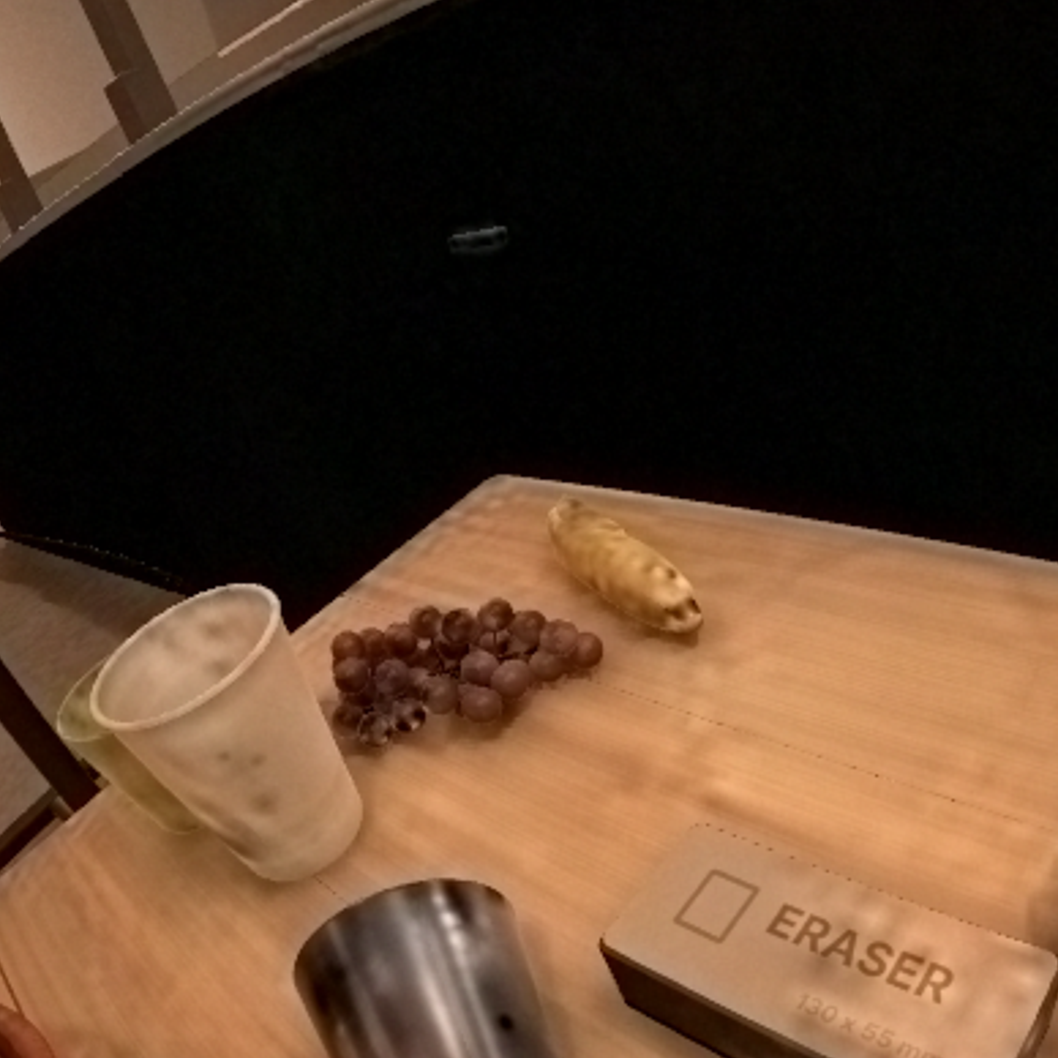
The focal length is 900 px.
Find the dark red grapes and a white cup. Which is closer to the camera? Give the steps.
Dark red grapes: at (478, 642), depth ≈ 44.8 cm
White cup: at (263, 737), depth ≈ 32.7 cm
Comparison: 32.7 < 44.8
Closer: white cup
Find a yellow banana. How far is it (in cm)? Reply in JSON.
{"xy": [584, 549], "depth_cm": 45.0}
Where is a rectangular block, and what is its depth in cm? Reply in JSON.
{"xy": [775, 963], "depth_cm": 22.1}
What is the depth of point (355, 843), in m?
0.379
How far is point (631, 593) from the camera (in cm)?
41.4
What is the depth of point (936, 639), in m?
0.343
